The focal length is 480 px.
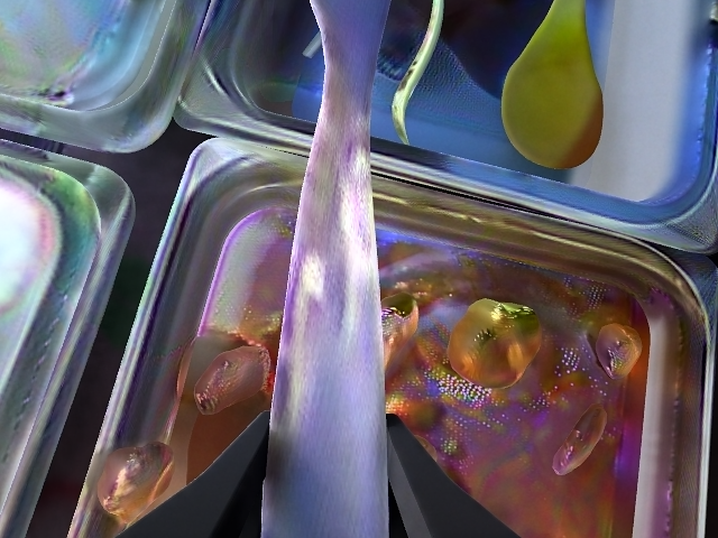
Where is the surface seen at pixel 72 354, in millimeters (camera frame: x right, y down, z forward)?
(-117, 35, 194)

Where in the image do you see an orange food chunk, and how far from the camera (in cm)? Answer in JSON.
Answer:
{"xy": [499, 344], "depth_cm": 21.5}

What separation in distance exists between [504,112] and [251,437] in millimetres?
247

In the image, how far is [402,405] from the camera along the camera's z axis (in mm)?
227

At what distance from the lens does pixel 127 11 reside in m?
0.23

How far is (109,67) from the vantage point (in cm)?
22.6

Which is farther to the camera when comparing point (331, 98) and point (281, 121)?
point (281, 121)

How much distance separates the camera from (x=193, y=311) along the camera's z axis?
21.9 centimetres

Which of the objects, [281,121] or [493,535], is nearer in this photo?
[493,535]

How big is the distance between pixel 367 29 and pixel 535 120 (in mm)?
193

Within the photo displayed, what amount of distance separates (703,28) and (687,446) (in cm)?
21.4

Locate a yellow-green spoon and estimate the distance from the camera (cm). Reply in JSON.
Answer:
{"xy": [548, 110], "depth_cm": 29.3}

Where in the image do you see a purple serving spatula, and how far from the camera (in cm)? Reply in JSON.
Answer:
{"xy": [307, 446], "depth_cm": 10.0}

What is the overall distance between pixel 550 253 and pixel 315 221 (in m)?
0.16

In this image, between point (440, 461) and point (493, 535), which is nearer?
point (493, 535)

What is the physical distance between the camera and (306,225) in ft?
0.37

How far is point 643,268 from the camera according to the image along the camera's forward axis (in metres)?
0.23

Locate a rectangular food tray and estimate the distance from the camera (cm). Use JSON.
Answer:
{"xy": [90, 307], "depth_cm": 19.7}

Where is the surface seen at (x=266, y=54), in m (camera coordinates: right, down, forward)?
(-0.052, -0.122, 0.269)

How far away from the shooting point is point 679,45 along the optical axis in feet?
0.87

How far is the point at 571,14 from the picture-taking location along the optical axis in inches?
11.73
